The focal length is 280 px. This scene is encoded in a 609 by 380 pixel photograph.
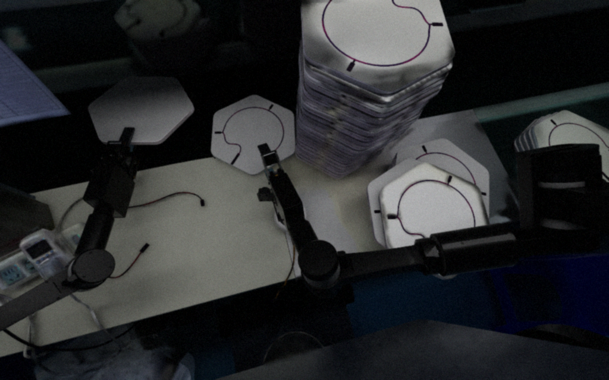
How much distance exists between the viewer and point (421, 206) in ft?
2.114

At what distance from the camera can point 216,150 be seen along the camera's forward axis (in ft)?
2.641

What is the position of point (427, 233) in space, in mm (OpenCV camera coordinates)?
(271, 95, 624)

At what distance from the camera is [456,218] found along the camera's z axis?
2.098 feet

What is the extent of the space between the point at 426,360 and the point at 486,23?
1.296 meters

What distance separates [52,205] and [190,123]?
0.411m

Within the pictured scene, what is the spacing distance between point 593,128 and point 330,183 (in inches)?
31.38

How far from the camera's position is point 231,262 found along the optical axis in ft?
2.343

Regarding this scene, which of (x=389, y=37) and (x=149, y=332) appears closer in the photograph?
(x=389, y=37)

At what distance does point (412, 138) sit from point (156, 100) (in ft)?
2.438

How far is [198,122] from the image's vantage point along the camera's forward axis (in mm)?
850

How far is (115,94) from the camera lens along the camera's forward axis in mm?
775

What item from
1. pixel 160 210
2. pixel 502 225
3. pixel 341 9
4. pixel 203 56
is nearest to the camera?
pixel 502 225

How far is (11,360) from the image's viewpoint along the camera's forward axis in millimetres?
1231

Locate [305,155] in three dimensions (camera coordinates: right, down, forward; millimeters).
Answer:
(2, -95, 778)

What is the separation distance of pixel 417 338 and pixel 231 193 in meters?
0.627

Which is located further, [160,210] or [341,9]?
[160,210]

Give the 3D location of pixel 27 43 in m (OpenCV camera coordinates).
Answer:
(-0.894, -0.473, 0.917)

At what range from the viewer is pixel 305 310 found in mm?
1165

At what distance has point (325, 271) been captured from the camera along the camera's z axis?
40.4 cm

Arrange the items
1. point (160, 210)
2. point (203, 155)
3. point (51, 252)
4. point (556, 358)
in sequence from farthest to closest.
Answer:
point (203, 155) → point (160, 210) → point (51, 252) → point (556, 358)

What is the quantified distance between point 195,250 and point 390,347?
598 millimetres

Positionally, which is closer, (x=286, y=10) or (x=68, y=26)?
(x=286, y=10)
